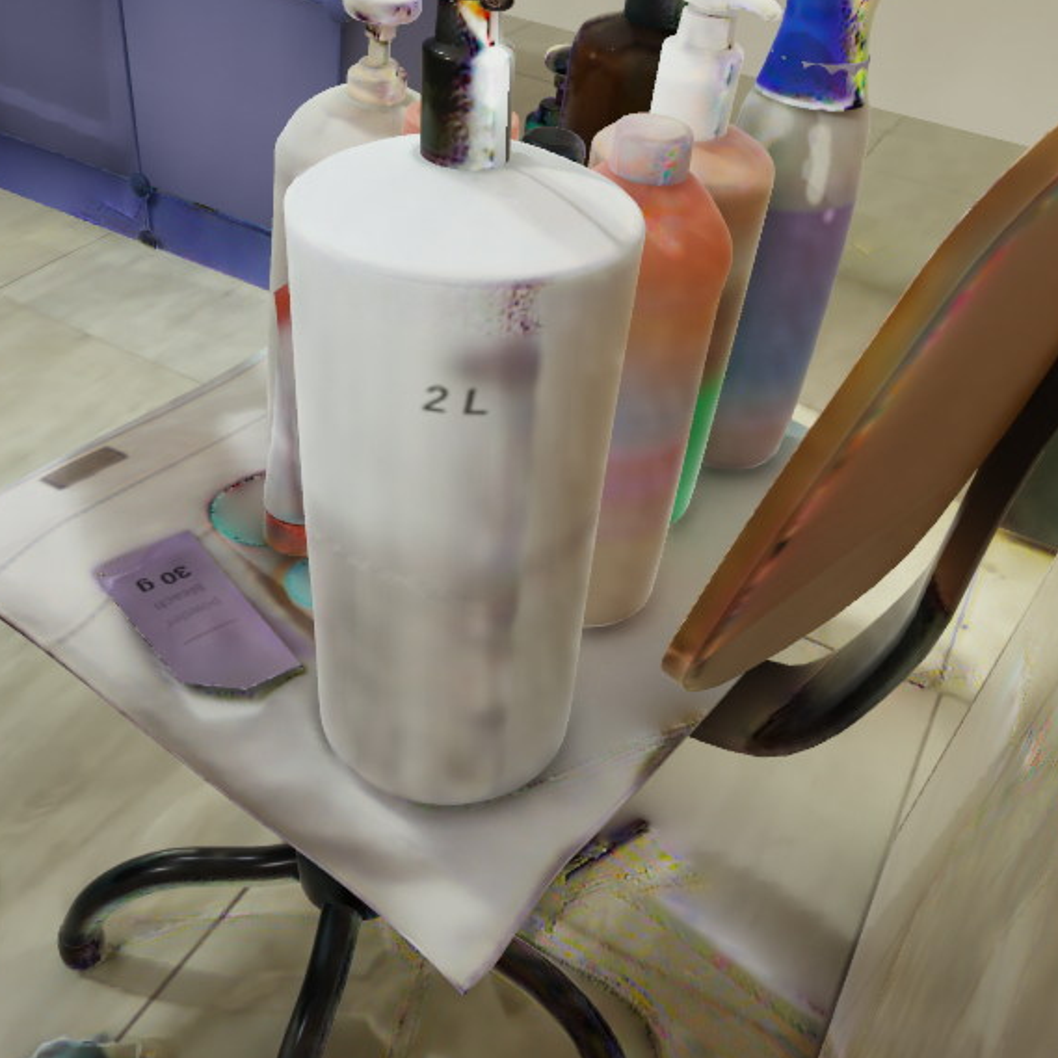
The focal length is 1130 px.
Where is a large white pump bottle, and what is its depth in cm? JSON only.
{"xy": [441, 380], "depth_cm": 34.3}
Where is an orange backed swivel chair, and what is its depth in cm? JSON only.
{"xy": [913, 432], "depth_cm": 28.6}
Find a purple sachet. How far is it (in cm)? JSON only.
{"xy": [186, 586], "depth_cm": 53.5}
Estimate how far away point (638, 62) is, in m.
0.51
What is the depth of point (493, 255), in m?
0.33
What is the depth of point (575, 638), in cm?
44.6
